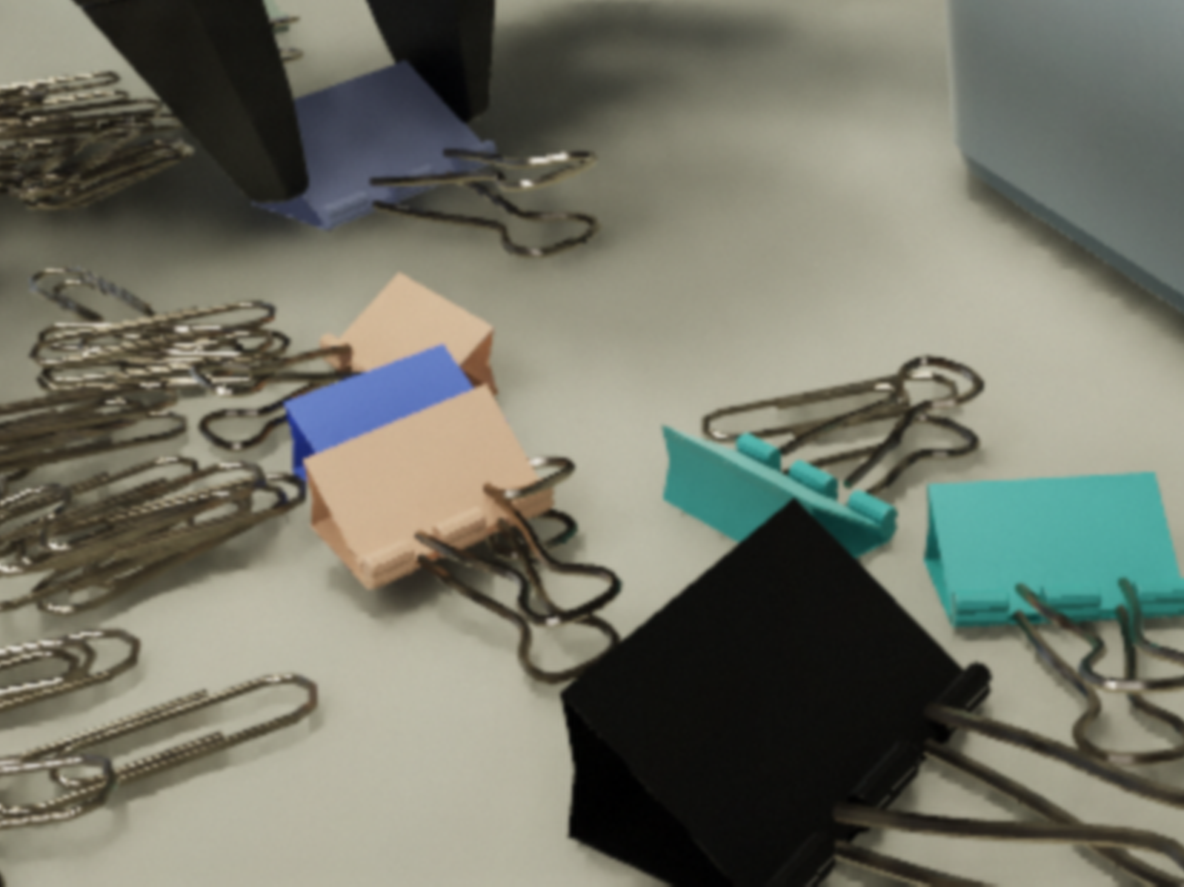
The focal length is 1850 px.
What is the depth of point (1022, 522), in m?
0.165
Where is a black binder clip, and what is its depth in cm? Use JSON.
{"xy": [770, 670], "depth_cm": 14.4}
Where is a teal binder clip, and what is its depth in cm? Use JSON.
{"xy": [1096, 550], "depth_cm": 16.3}
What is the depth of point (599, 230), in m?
0.246
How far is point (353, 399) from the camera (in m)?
0.194
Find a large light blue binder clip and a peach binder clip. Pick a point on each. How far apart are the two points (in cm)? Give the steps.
Large light blue binder clip: at (381, 164), depth ≈ 26.6 cm
Peach binder clip: at (404, 316), depth ≈ 21.4 cm
Offset across the image ≈ 2.4 cm
Depth offset = 26.6 - 21.4 = 5.2 cm
Distance = sqrt(offset across the image^2 + depth offset^2) = sqrt(2.4^2 + 5.2^2) = 5.7 cm
